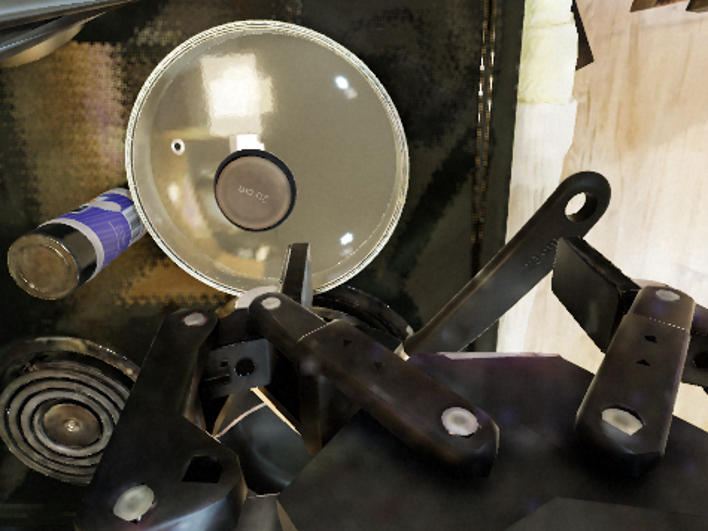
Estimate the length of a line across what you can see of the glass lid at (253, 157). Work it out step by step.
True size ≈ 20.4 cm
Edge pixels: (125, 160), (408, 154)
Apparent size = sqrt((408 - 125)^2 + (160 - 154)^2) = 283 px
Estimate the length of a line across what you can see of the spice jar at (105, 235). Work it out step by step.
True size ≈ 4.2 cm
Edge pixels: (81, 206), (120, 253)
Apparent size = sqrt((120 - 81)^2 + (253 - 206)^2) = 61 px
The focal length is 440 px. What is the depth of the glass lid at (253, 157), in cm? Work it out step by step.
Depth = focal length * true size / apparent size = 440 * 20.4 / 283 = 31.7 cm
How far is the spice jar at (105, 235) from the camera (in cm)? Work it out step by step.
Depth = focal length * true size / apparent size = 440 * 4.2 / 61 = 30.3 cm
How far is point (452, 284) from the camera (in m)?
0.384
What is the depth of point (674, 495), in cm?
6.4
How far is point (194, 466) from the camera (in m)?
0.071
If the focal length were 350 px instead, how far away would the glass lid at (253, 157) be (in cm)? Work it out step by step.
Depth = focal length * true size / apparent size = 350 * 20.4 / 283 = 25.2 cm
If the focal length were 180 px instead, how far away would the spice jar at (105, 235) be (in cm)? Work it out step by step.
Depth = focal length * true size / apparent size = 180 * 4.2 / 61 = 12.4 cm
